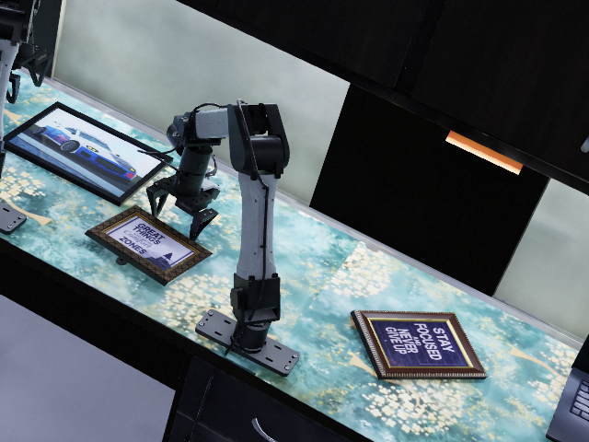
Verify: the spot at pixel (56, 158) has smaller depth from the camera than the spot at pixel (525, 55). Yes or no?
no
distance from camera to the spot at pixel (88, 125), in meters? Leave out the unit.
2.58
how far away is the spot at pixel (56, 158) from the spot at pixel (428, 350)
In meters, please. Leave out the unit.
0.91
Give me the direct distance from the spot at pixel (173, 179) to the spot at pixel (525, 55). In meters, please. Leave out the unit.
0.87
Please compute the straight-line distance between the spot at pixel (88, 125) and the spot at pixel (144, 249). In meters, please. Leave out the unit.
0.45
What distance separates the spot at pixel (144, 249) from the camera, in meters? Leave out the unit.
2.26
Estimate the distance between the camera and the spot at pixel (165, 195). In meters, please. Leave out the unit.
2.37
So how far away from us is the spot at pixel (173, 179) in this picture, in meters? Leave out the unit.
2.34
